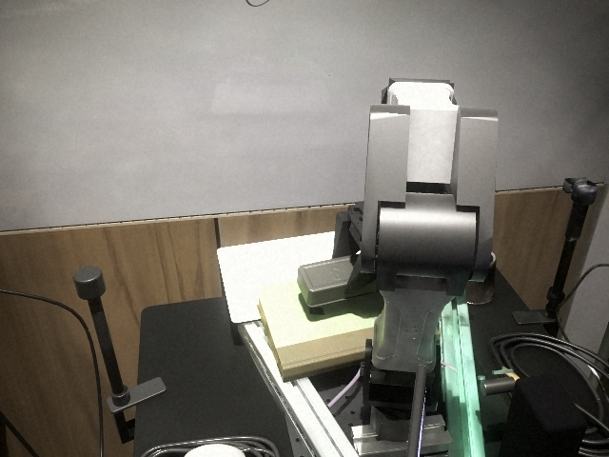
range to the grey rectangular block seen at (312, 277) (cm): 76.1
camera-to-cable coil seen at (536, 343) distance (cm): 86.4
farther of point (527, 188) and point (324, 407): point (527, 188)
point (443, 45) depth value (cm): 116.3
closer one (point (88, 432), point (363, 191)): point (363, 191)
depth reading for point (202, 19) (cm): 107.1
